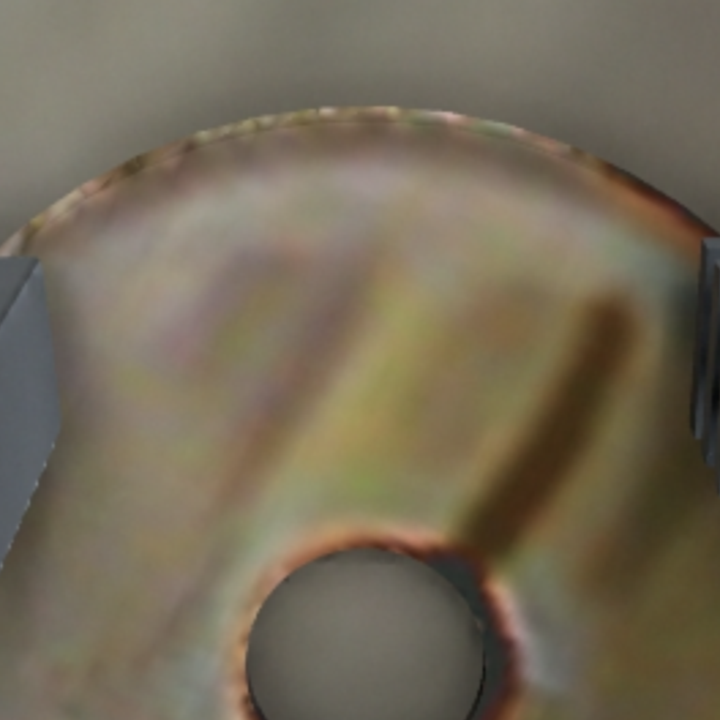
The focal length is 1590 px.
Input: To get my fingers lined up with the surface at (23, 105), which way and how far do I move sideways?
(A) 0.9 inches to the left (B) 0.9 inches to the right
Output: A
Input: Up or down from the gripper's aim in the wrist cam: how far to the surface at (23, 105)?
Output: 0.5 inches up.
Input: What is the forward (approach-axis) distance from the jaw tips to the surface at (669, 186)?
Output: 0.3 inches.
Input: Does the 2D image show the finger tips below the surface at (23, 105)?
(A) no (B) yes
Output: B
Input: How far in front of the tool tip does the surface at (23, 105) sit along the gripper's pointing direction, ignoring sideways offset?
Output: 0.3 inches.
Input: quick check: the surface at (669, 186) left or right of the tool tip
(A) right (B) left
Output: A
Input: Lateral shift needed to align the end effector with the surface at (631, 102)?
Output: 0.6 inches to the right.
